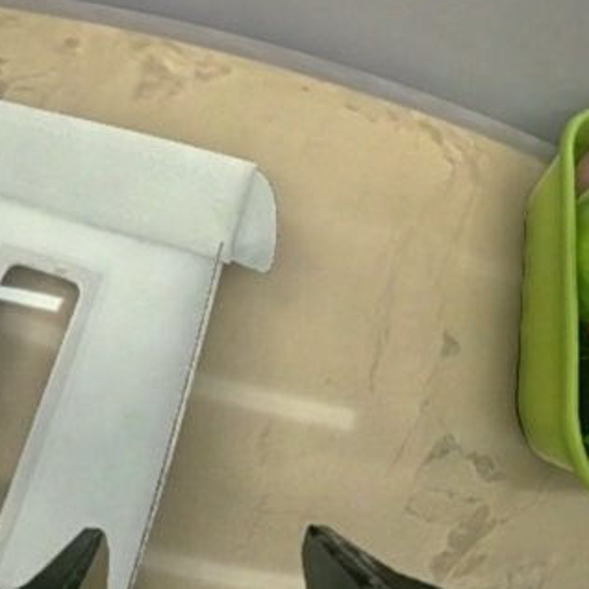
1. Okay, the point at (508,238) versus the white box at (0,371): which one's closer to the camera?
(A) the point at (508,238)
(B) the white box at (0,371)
B
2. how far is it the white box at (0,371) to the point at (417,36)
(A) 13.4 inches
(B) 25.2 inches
A
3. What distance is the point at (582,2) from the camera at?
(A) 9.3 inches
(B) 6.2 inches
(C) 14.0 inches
A
